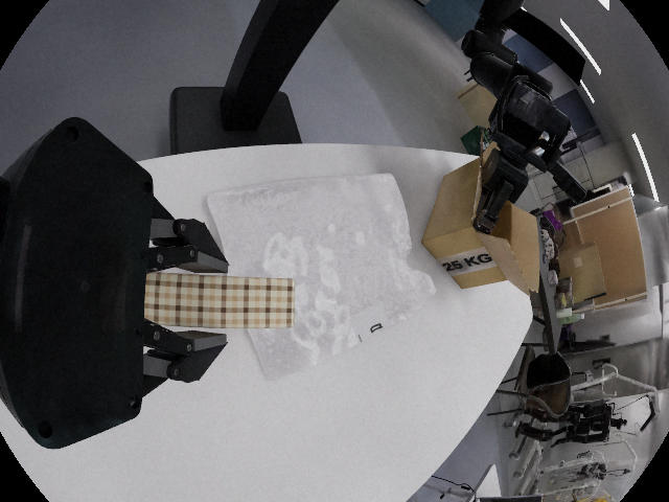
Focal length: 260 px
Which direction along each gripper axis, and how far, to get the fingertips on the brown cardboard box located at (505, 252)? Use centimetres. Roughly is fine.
30 centimeters to the right, 6 centimeters up, 16 centimeters forward
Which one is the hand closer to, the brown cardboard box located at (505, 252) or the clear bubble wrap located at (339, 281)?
the clear bubble wrap
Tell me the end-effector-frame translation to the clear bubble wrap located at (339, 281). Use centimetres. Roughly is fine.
8 centimeters to the right, 3 centimeters up, 15 centimeters forward
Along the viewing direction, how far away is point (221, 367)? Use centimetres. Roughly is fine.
22 centimeters
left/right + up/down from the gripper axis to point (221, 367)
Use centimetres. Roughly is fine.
4 centimeters to the left, 6 centimeters down
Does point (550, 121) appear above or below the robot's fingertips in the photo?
above
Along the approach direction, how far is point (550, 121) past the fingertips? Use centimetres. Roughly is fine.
5 centimeters
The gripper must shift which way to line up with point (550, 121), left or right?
right
